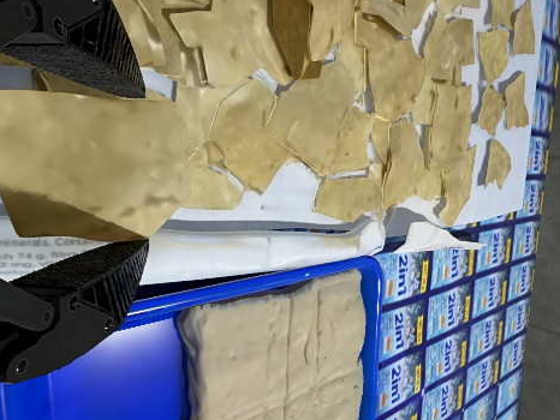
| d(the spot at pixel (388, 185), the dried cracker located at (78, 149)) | 0.319 meters. |
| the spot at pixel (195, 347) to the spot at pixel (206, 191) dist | 0.121 meters. |
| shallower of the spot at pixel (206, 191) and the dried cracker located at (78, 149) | The dried cracker located at (78, 149). |
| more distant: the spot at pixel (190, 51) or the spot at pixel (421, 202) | The spot at pixel (421, 202). |
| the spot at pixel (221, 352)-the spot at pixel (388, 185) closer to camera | The spot at pixel (221, 352). |
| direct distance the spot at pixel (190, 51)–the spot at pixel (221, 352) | 0.231 meters. |
